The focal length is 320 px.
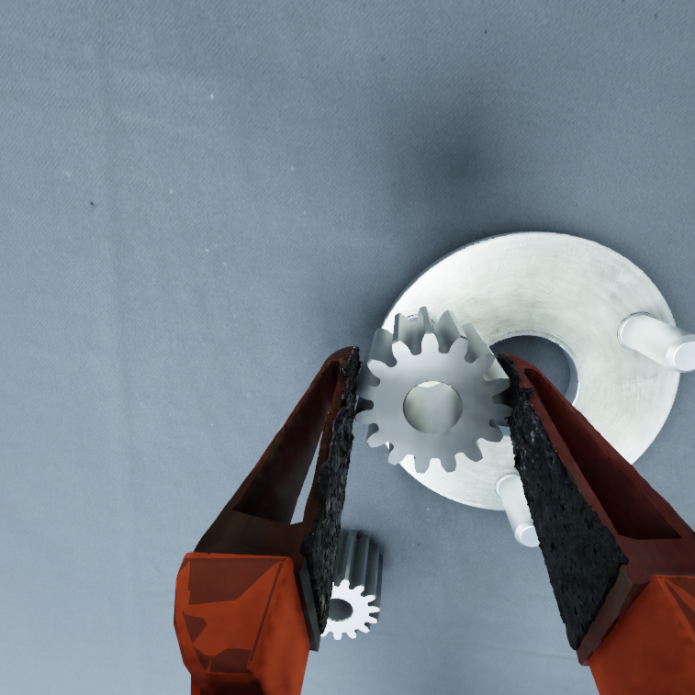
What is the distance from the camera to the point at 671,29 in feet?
0.259

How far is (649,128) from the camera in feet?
0.302

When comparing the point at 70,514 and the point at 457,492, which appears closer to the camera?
the point at 457,492

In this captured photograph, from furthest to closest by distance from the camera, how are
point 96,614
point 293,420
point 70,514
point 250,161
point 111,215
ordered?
point 96,614 > point 70,514 > point 111,215 > point 250,161 > point 293,420

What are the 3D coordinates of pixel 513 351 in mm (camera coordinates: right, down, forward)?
(79, 0, 137)

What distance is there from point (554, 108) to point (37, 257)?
0.228 m

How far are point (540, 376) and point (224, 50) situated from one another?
6.26 inches

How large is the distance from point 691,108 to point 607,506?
146 mm

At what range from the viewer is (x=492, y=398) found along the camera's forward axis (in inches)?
3.25

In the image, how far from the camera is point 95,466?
8.07 inches

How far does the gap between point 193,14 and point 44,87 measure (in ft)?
0.220

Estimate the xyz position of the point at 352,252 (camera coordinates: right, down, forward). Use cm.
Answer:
(0.5, -4.3, 13.3)

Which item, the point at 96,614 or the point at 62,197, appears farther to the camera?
the point at 96,614

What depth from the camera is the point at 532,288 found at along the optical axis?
0.117 metres

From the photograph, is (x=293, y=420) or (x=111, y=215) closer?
(x=293, y=420)

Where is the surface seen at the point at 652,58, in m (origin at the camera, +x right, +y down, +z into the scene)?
(0.111, -0.106, 0.083)

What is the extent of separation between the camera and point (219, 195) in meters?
0.134

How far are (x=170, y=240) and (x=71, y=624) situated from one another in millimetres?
262

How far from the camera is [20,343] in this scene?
0.594ft

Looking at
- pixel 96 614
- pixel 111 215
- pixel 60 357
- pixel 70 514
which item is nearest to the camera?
pixel 111 215

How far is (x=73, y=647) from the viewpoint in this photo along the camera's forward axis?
0.270 metres

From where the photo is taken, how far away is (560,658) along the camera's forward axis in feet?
0.684

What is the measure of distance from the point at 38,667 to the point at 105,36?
37.9 centimetres
